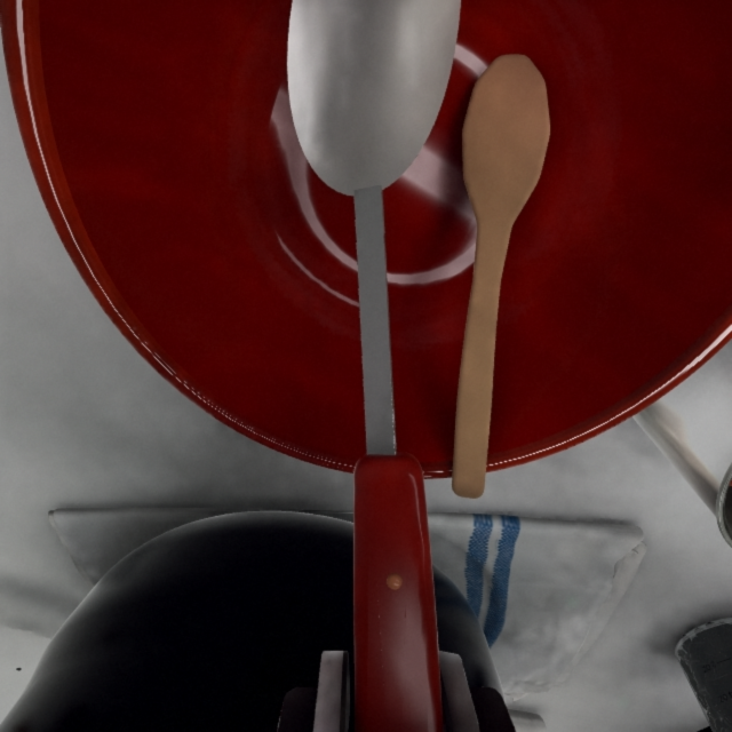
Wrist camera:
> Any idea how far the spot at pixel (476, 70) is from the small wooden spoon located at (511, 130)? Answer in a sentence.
distance from the spot at pixel (476, 70) to the small wooden spoon located at (511, 130) is roughly 2.0 cm
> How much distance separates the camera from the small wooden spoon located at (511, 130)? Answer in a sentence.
The small wooden spoon located at (511, 130) is at a depth of 11.1 cm.
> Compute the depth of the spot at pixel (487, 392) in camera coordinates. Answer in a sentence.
Seen from the camera, the spot at pixel (487, 392) lies at a depth of 11.4 cm.
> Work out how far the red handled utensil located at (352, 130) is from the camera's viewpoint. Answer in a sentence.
The z-distance from the camera to the red handled utensil located at (352, 130) is 7.9 cm.
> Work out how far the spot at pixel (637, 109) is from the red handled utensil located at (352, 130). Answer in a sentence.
The direct distance between the spot at pixel (637, 109) and the red handled utensil located at (352, 130) works out to 7.9 cm.
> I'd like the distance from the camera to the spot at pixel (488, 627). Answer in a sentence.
Measured from the camera, the spot at pixel (488, 627) is 26.2 cm away.
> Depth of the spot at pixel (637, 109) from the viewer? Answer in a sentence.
The spot at pixel (637, 109) has a depth from the camera of 10.3 cm.
